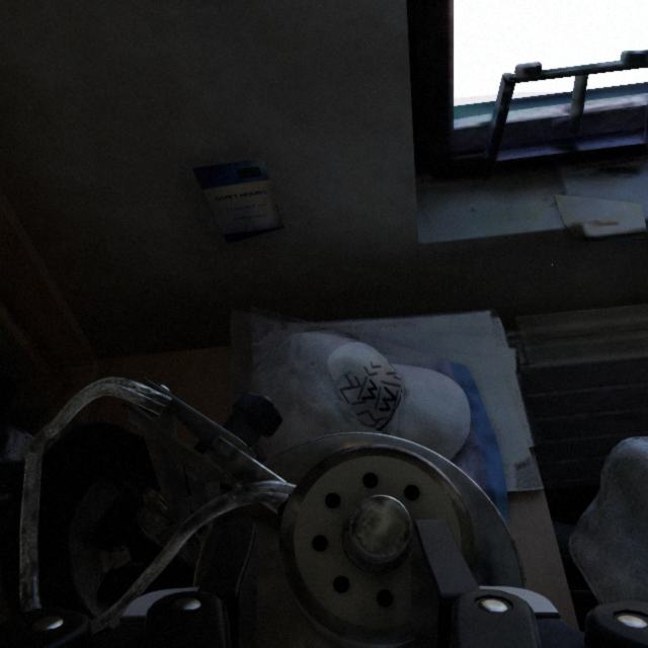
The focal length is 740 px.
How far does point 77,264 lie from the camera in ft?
3.702

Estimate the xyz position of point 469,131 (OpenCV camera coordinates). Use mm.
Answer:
(227, -302, 1163)

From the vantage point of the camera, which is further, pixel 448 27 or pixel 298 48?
pixel 448 27

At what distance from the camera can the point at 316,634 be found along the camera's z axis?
0.793 ft

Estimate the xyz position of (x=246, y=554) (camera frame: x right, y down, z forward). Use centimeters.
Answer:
(-1.4, 4.2, 13.6)

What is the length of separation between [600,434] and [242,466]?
1178mm

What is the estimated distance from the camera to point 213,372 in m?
1.017

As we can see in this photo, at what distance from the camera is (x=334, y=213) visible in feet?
3.484

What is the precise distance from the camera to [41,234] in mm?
1083

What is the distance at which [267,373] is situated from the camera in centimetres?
85.9

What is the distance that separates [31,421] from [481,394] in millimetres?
581

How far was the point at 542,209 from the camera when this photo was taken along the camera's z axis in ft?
3.689

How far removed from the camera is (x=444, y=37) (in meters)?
1.049

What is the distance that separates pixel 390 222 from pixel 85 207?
1.420 ft

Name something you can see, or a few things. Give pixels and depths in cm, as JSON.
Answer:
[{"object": "papers", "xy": [510, 414], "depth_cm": 90.1}, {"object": "leaflets", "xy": [584, 226], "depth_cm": 108.3}]

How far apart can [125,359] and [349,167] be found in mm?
414

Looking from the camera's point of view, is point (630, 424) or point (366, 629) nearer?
point (366, 629)

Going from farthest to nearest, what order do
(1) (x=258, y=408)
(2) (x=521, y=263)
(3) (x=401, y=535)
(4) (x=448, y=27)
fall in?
(2) (x=521, y=263), (4) (x=448, y=27), (1) (x=258, y=408), (3) (x=401, y=535)
